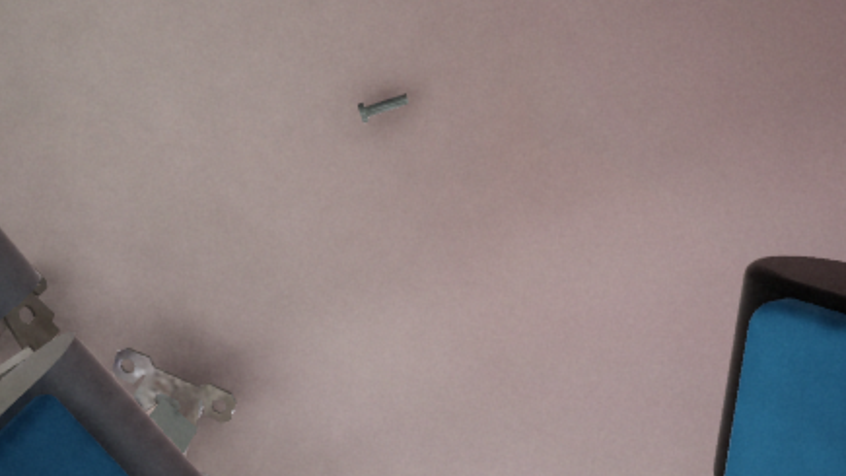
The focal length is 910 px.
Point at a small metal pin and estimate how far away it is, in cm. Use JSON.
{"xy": [386, 105], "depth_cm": 23.0}
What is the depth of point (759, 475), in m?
0.08
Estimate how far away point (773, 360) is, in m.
0.08
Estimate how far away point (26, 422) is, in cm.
8.6
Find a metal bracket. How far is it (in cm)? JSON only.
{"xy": [193, 397], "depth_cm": 23.7}
